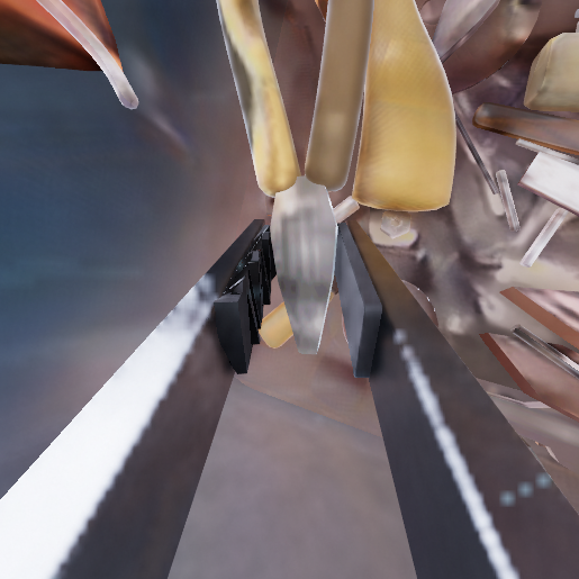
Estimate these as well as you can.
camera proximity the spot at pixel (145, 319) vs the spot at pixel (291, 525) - the spot at pixel (291, 525)
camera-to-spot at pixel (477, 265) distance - 4.2 inches
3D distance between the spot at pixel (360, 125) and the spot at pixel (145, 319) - 6.3 inches
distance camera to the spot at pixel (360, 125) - 4.8 inches
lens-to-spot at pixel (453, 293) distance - 4.3 inches
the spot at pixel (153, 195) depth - 4.3 inches
